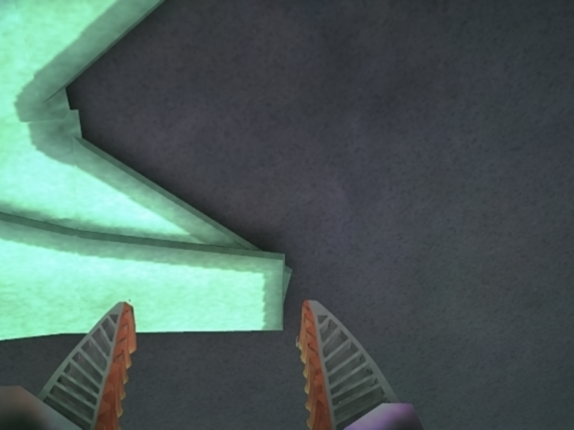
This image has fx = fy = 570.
[request] how much to move the arm left or right and up or down so it lines up with the surface at column 272, row 78
[reply] 1.7 centimetres right, 5.1 centimetres up
[request] Are you pointing at the surface at column 401, row 281 closely enough that the miss is under 5 centimetres? True or false?
[reply] False
[request] How much does the wrist need to advance for the fingertips to be even with the surface at column 272, row 78?
[reply] About 4.9 centimetres
[request] Along the approach vector, what's the offset from the TCP to the surface at column 401, row 281?
[reply] About 6.4 centimetres
